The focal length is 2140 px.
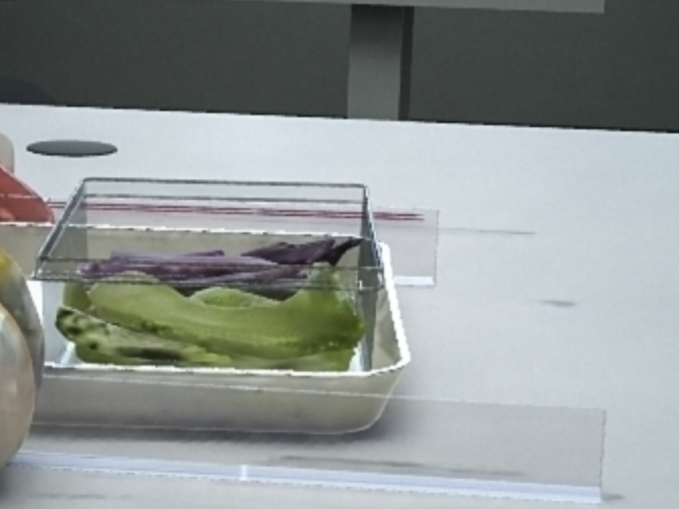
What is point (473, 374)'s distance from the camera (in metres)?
0.878

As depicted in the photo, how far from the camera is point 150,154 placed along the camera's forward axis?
1.393 m

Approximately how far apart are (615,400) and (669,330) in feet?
0.423

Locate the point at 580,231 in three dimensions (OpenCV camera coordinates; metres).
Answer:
(0.134, -0.013, 1.189)

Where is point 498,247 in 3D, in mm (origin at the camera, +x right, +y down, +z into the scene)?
(84, -4, 1136)

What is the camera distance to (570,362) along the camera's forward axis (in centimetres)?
90.3

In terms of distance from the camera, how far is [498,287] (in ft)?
3.412

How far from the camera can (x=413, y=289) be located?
40.49 inches

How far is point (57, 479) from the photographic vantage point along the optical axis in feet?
2.368

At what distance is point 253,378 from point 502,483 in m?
0.099

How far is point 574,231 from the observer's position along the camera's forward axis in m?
1.188

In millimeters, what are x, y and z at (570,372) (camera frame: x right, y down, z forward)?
(96, 49, 887)

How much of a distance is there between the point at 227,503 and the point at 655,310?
0.358 metres

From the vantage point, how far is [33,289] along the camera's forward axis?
0.986 metres

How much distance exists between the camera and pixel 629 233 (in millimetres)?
1188

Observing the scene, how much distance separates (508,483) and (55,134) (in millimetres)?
789
